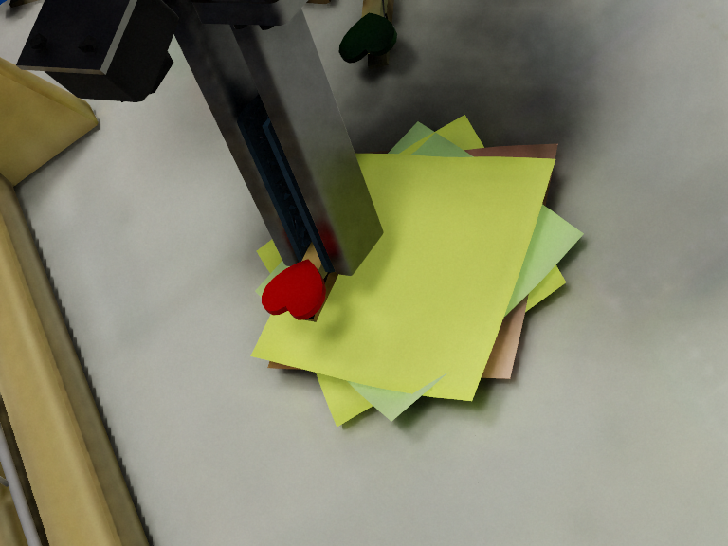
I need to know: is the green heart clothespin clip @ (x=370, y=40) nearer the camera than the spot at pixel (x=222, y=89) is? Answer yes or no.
No

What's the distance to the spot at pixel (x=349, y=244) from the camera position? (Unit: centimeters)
39.3 cm

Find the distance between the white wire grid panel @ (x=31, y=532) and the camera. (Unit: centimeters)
40.2 cm

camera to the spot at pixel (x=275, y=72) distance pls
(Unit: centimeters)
35.5 cm

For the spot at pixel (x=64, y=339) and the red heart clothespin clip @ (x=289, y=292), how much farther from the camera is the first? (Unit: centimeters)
6.8 cm

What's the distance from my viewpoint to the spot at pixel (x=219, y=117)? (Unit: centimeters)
37.7 cm

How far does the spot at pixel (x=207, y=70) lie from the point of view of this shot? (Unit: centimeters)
36.6 cm

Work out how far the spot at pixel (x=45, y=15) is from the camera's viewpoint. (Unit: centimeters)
32.3 cm

